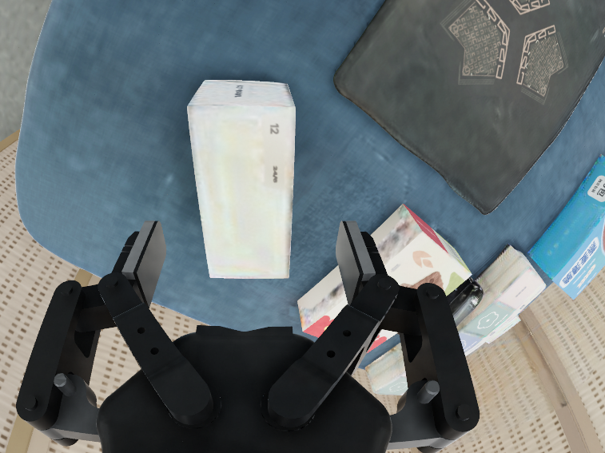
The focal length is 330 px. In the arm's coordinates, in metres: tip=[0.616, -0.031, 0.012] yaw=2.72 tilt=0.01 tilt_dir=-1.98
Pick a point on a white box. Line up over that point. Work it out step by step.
White box: at (251, 182)
Going straight down, the gripper lands at: (252, 187)
Error right in the picture ≈ -0.001 m
Error up in the picture ≈ 0.004 m
Picture right, in the arm's axes = (cos(yaw), sin(yaw)) = (cos(2.72), sin(2.72)) = (-0.912, 0.409)
Picture up, in the arm's axes = (-sin(yaw), cos(yaw)) = (-0.409, -0.912)
Move = error right × picture right + error up × picture up = -0.001 × (-0.912, 0.409) + 0.004 × (-0.409, -0.912) = (-0.001, -0.004) m
Target = tip + move = (0.616, -0.031) + (-0.001, -0.004) = (0.615, -0.035) m
Distance to move = √((-0.001)² + (-0.004)²) = 0.004 m
Lined up already (within 0.02 m)? 0.004 < 0.02, so yes
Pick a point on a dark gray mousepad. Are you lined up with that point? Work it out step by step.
Dark gray mousepad: at (448, 41)
Going straight down, the gripper lands at: (252, 187)
Error right in the picture ≈ 0.143 m
Error up in the picture ≈ 0.094 m
Picture right, in the arm's axes = (cos(yaw), sin(yaw)) = (cos(2.72), sin(2.72)) = (-0.912, 0.409)
Picture up, in the arm's axes = (-sin(yaw), cos(yaw)) = (-0.409, -0.912)
Move = error right × picture right + error up × picture up = 0.143 × (-0.912, 0.409) + 0.094 × (-0.409, -0.912) = (-0.169, -0.027) m
Target = tip + move = (0.616, -0.031) + (-0.169, -0.027) = (0.447, -0.058) m
Distance to move = √((-0.169)² + (-0.027)²) = 0.171 m
Lined up (within 0.02 m)? 0.171 ≥ 0.02, so no
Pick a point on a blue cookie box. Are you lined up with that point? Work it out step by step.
Blue cookie box: at (570, 240)
Going straight down, the gripper lands at: (252, 187)
Error right in the picture ≈ 0.365 m
Error up in the picture ≈ -0.078 m
Picture right, in the arm's axes = (cos(yaw), sin(yaw)) = (cos(2.72), sin(2.72)) = (-0.912, 0.409)
Picture up, in the arm's axes = (-sin(yaw), cos(yaw)) = (-0.409, -0.912)
Move = error right × picture right + error up × picture up = 0.365 × (-0.912, 0.409) + (-0.078) × (-0.409, -0.912) = (-0.301, 0.220) m
Target = tip + move = (0.616, -0.031) + (-0.301, 0.220) = (0.315, 0.189) m
Distance to move = √((-0.301)² + 0.220²) = 0.373 m
Lined up (within 0.02 m)? 0.373 ≥ 0.02, so no
